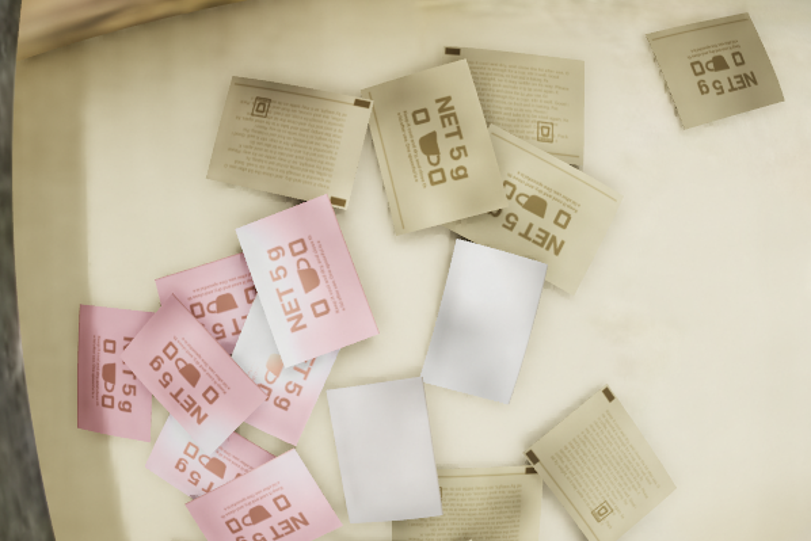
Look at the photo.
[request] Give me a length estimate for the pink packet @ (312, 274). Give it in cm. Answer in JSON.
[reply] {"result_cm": 5.8}
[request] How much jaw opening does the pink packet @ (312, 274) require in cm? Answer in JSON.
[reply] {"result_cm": 3.9}
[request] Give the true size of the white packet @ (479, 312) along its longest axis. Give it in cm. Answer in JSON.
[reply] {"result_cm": 5.8}
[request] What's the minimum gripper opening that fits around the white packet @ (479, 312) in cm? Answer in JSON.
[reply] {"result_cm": 3.7}
